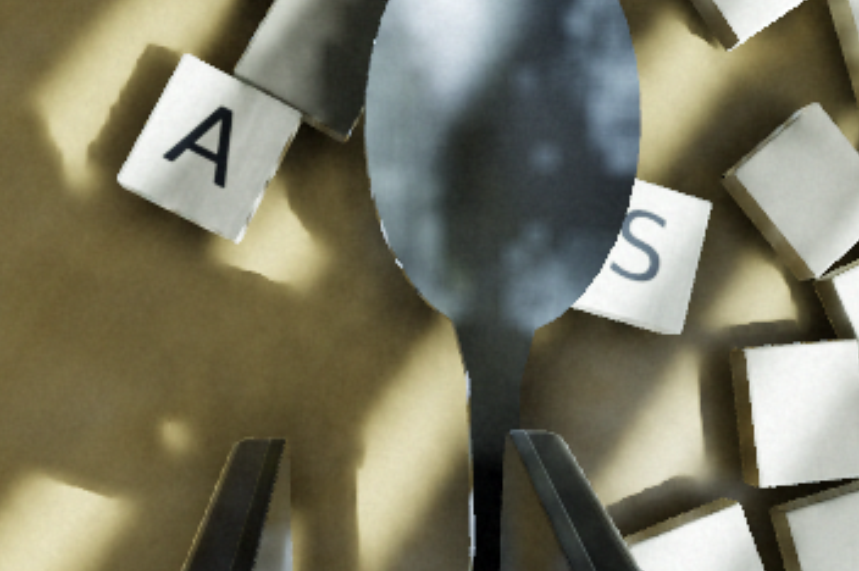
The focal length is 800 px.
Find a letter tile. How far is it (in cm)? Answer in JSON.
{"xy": [796, 420], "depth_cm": 11.6}
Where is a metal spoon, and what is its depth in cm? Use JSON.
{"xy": [528, 145], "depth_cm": 11.7}
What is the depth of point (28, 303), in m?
0.109
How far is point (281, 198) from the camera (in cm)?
11.4
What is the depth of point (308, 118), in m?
0.112
